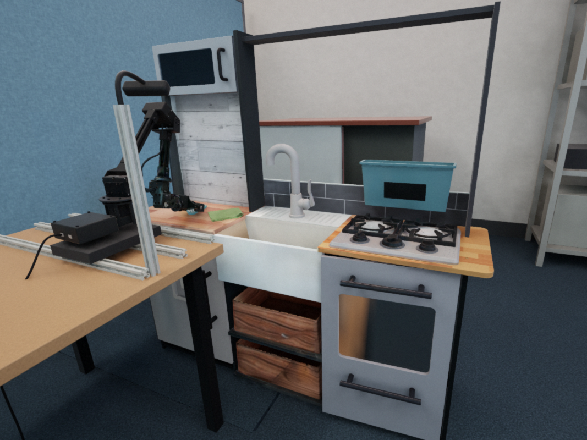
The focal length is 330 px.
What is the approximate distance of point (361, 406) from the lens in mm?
933

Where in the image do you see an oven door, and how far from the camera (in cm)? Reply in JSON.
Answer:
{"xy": [387, 320], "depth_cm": 82.9}

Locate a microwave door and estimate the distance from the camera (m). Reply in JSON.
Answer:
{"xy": [206, 67], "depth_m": 1.082}

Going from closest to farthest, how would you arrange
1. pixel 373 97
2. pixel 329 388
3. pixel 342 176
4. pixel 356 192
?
pixel 329 388, pixel 356 192, pixel 342 176, pixel 373 97

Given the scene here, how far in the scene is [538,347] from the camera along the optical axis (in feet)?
4.003

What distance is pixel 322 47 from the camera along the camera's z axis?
248.0 cm

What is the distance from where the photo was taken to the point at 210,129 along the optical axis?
1.203 metres

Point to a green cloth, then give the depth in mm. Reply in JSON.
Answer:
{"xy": [217, 216], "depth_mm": 1123}

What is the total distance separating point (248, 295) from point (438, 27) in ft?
6.840

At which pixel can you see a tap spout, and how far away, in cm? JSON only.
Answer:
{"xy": [296, 176], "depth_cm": 105.0}

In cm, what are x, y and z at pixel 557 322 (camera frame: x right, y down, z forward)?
(112.7, 43.6, 135.7)

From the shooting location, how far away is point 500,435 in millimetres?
908

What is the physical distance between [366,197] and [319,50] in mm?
1918

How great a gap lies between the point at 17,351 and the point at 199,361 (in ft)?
1.516

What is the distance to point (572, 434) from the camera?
89.2 cm

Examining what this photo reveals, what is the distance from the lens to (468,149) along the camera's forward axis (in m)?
2.228

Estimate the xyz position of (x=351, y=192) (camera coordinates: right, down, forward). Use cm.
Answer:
(18.9, -9.0, 107.0)

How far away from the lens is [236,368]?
1.198 metres

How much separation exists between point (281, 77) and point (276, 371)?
2302mm

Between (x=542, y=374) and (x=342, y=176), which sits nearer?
(x=542, y=374)

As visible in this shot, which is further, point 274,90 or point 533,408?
point 274,90
